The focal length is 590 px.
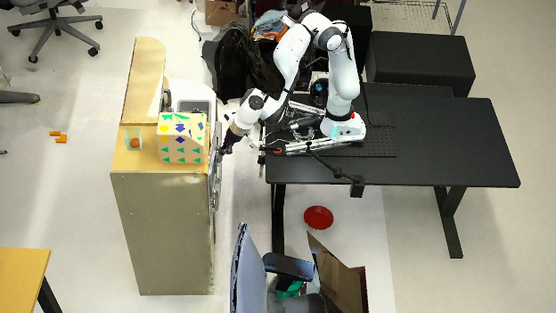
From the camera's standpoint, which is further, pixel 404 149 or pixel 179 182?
pixel 404 149

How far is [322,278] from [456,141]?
3.294ft

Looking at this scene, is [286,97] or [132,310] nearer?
[286,97]

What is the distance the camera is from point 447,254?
3.382 metres

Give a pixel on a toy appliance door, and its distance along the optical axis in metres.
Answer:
(213, 175), 2.609 metres

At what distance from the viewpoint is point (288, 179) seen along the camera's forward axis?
9.081 ft

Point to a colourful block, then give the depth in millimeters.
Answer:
[181,143], 2305 millimeters

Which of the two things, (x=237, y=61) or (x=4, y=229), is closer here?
(x=4, y=229)

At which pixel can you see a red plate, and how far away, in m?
[313,215], 3.478 m

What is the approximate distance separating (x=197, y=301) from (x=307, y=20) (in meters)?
1.582

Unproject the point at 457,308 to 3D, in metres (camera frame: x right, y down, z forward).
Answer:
(0.959, 0.809, 3.168)

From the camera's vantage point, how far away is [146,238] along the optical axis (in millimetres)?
2699

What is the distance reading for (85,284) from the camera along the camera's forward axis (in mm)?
3134

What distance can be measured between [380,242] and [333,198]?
1.297ft

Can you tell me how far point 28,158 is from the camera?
12.019 ft

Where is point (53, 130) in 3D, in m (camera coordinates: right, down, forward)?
(-1.440, -0.166, 3.822)

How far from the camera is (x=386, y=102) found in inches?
123.86

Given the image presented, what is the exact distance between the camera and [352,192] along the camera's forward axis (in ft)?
9.019

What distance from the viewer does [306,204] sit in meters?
3.554

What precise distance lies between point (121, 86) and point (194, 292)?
169.2 centimetres
